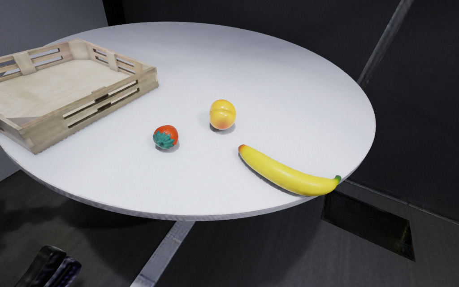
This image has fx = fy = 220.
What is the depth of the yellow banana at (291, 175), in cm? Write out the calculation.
Real size: about 15.1 cm
Edge pixels: (243, 160), (333, 189)
Size in the image = sqrt((333 - 243)^2 + (189 - 160)^2) = 95 px
Distance = focal length * real size / size in the image = 220 * 15.1 / 95 = 35.0 cm
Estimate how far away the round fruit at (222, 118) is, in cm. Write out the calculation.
Real size: about 6.0 cm
Edge pixels: (222, 99), (222, 129)
Size in the image = 129 - 99 = 30 px
Distance = focal length * real size / size in the image = 220 * 6.0 / 30 = 44.0 cm
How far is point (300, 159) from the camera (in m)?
0.429
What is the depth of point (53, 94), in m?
0.490
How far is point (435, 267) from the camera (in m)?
1.067
